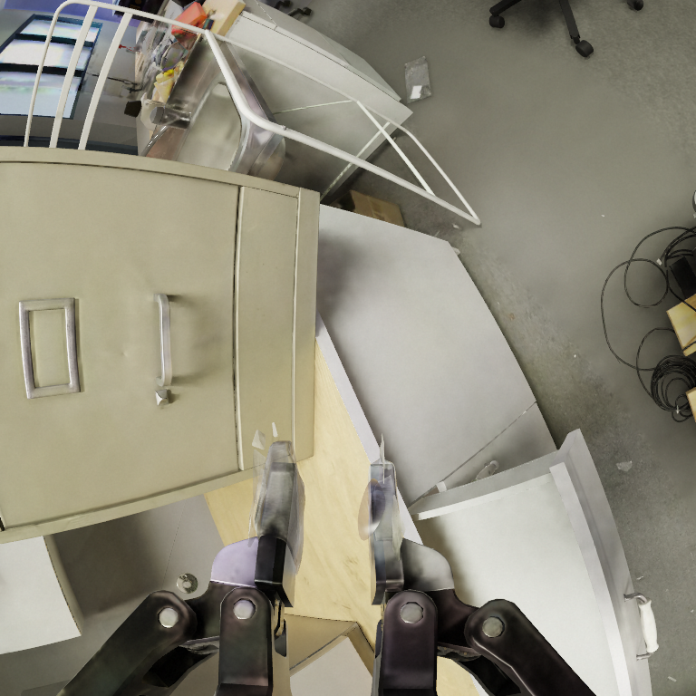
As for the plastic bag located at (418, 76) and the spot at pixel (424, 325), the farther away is the plastic bag located at (418, 76).
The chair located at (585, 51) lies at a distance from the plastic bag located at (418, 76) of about 75.0 centimetres.
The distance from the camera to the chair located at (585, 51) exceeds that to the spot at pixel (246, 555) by 67.4 centimetres.
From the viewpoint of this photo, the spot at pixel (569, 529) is 38.7 centimetres away.
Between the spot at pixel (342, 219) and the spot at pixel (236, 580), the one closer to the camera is the spot at pixel (236, 580).
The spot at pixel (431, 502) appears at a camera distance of 49.7 centimetres.
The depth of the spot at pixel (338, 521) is 50.3 centimetres.
